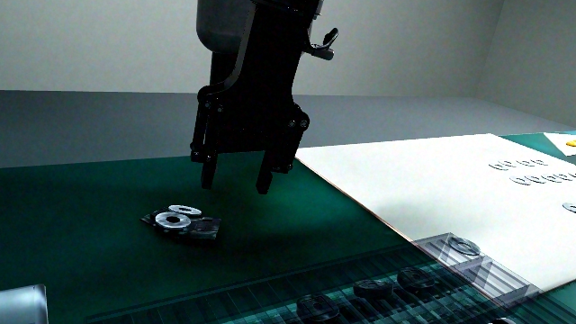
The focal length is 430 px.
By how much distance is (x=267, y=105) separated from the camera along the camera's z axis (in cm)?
33.4

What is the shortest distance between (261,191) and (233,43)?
348 millimetres

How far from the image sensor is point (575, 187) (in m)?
0.722

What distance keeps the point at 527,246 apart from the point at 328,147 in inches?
13.34

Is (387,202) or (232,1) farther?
(232,1)

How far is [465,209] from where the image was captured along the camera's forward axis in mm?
568

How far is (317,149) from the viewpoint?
0.709m

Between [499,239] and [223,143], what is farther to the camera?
[223,143]

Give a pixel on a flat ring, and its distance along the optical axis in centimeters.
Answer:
[178,208], 44.9 centimeters

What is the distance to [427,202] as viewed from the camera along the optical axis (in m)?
0.568

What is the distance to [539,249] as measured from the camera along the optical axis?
0.489 m

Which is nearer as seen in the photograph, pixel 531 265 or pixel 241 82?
pixel 241 82

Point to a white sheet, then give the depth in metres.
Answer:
(561,138), 1.084 metres

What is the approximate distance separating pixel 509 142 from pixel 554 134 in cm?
25.8

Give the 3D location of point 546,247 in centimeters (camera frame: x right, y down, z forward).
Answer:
(30.3, 10.0, 49.9)

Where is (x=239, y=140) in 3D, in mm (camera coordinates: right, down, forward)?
(-81, -36, 717)

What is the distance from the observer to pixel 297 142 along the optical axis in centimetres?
35.9

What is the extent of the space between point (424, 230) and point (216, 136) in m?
0.284

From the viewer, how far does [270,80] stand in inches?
12.84
